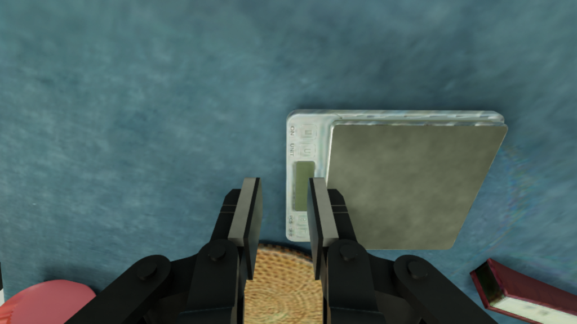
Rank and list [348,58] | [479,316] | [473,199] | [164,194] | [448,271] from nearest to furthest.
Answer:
[479,316]
[348,58]
[473,199]
[164,194]
[448,271]

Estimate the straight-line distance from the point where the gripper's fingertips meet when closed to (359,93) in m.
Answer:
0.083

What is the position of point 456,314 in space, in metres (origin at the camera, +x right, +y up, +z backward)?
(0.041, -0.037, -0.065)

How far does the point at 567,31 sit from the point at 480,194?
0.109 meters

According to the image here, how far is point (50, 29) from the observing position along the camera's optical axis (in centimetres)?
13.8

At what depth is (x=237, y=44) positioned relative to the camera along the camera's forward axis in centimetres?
14.3

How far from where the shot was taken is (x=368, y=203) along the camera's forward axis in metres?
0.175

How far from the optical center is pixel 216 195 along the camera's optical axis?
0.644ft

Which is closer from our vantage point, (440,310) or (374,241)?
(440,310)

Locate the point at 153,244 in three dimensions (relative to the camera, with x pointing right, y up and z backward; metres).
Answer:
(-0.112, -0.068, -0.222)

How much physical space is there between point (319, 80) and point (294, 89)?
0.015m

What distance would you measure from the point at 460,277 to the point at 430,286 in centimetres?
22.6

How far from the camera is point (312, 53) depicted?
0.478ft

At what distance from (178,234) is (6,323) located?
14.4cm

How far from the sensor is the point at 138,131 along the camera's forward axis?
169mm

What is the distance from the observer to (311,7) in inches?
5.29

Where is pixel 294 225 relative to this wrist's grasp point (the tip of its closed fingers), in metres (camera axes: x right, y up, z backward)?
(0.007, -0.029, -0.080)

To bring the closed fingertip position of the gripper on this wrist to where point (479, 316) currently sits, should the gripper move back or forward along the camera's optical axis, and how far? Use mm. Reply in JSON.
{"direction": "back", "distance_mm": 53}

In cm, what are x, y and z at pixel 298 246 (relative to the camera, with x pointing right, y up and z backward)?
(0.8, -7.1, -22.5)

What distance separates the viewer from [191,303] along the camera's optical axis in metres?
0.067

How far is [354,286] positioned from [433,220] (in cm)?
13.9

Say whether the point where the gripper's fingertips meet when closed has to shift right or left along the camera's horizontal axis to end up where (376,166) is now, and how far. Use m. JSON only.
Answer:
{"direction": "right", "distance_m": 0.054}

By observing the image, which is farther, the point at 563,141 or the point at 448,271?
the point at 448,271

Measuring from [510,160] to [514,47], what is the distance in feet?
0.253

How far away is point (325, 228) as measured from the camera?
3.55 inches

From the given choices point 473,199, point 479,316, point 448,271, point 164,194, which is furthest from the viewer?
point 448,271

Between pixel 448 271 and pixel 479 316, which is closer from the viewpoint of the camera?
pixel 479 316
